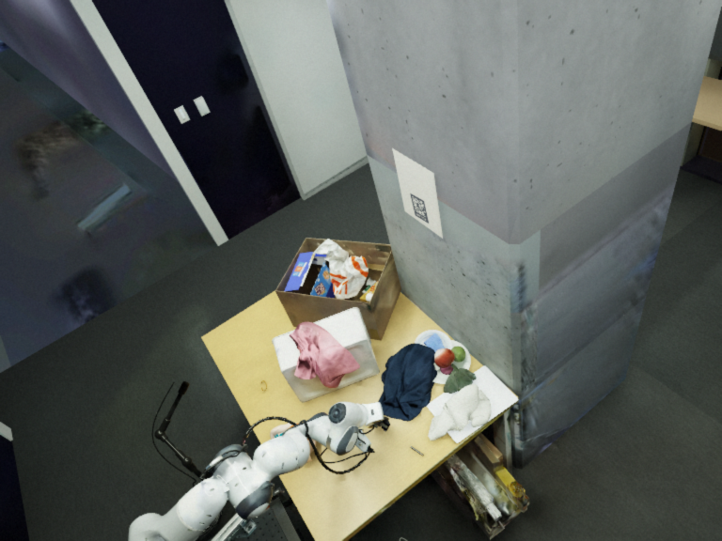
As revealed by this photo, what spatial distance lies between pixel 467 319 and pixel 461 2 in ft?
3.922

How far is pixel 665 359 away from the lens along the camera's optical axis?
8.854 feet

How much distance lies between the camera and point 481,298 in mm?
1755

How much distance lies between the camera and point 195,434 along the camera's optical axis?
3.049 m

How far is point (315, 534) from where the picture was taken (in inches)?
69.89

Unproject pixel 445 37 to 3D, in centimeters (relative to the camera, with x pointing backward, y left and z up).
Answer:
(-116.2, -19.3, 53.6)

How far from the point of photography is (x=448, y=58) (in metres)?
1.193

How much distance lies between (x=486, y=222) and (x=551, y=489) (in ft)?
5.214

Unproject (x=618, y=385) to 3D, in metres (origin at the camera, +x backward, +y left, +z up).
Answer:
(-2.658, -1.349, -0.604)

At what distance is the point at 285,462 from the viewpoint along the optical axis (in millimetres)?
1486

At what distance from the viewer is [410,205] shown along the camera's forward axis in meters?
1.817

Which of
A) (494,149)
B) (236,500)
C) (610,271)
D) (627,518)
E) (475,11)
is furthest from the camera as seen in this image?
(627,518)

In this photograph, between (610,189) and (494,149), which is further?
(610,189)

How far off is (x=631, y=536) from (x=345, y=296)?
5.308ft

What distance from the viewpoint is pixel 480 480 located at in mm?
2284

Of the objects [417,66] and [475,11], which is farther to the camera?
[417,66]

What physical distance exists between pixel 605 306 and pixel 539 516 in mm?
1044
